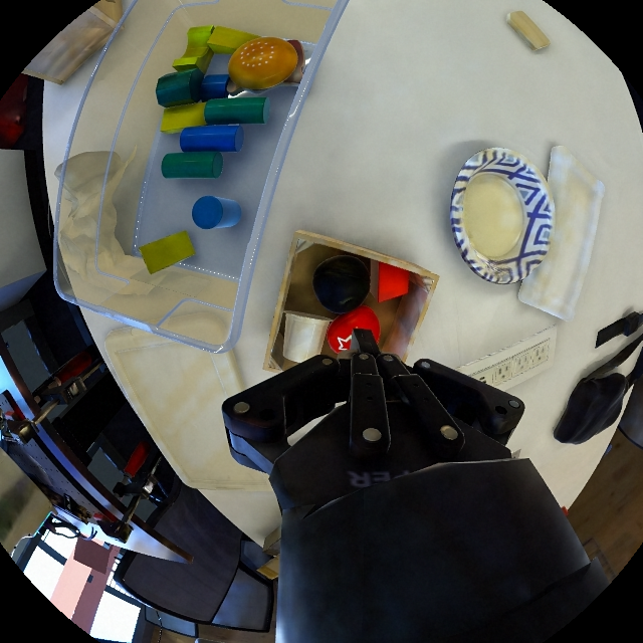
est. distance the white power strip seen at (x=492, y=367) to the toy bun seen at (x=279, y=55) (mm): 457
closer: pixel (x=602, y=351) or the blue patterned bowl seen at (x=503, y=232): blue patterned bowl seen at (x=503, y=232)
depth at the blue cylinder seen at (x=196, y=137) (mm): 196
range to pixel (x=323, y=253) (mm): 270
